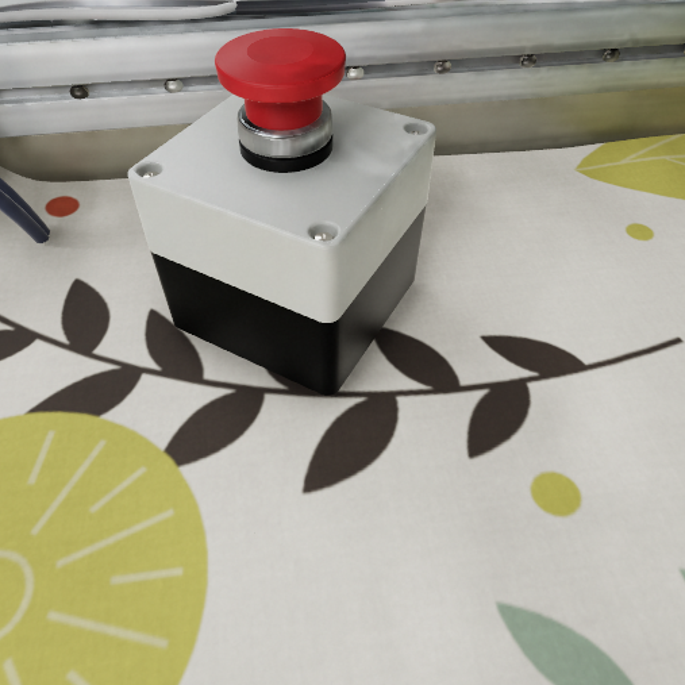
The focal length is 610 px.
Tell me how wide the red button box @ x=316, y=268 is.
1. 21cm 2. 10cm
2

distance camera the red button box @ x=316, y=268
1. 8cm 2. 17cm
2

